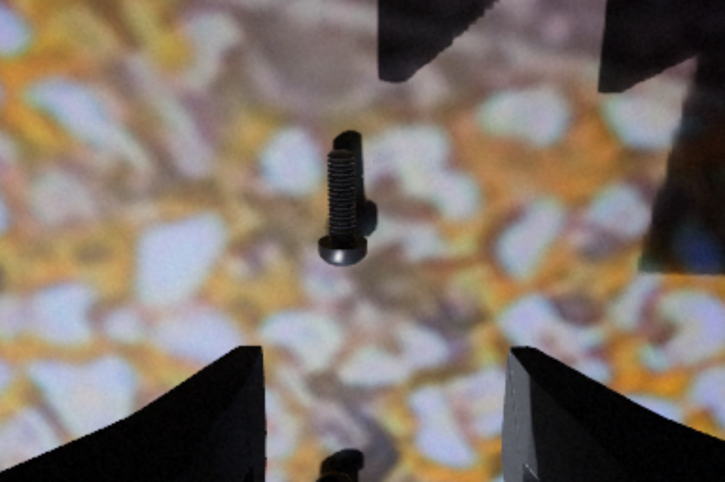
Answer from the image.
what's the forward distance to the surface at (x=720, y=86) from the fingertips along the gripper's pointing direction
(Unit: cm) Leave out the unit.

3.9

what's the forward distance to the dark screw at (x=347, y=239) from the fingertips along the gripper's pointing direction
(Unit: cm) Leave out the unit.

3.6

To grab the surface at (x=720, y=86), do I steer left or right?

right

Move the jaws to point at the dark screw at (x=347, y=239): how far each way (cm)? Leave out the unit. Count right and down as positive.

(-0.4, -0.2)

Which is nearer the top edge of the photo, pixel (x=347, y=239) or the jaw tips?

pixel (x=347, y=239)

